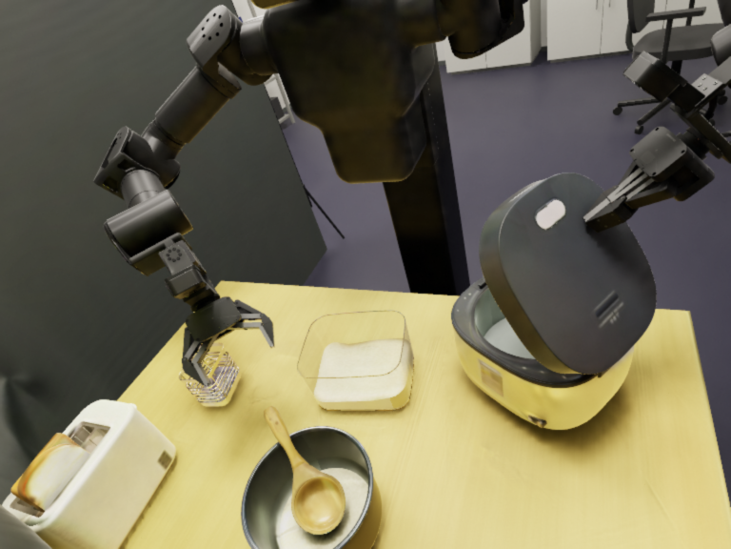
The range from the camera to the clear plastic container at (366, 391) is 78.5 cm.
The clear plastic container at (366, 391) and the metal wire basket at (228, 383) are 36.7 cm apart.
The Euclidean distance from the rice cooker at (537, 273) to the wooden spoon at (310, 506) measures 50.5 cm.
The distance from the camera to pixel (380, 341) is 91.9 cm.
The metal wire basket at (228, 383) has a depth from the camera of 97.5 cm.
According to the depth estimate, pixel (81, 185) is 136.8 cm from the camera.
